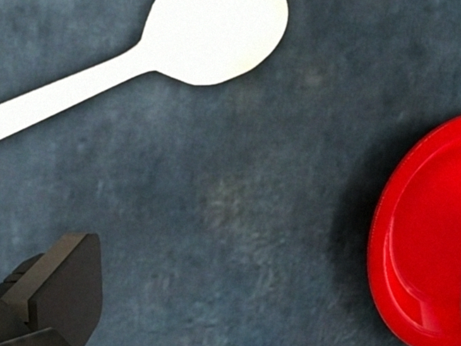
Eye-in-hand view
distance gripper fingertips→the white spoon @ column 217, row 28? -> 82 millimeters
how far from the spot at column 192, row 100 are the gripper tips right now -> 72 millimeters
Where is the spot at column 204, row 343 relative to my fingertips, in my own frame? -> left: 27 millimeters, down: 54 millimeters, forward: 58 millimeters
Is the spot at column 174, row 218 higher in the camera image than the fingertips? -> yes
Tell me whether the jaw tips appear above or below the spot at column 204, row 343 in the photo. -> above
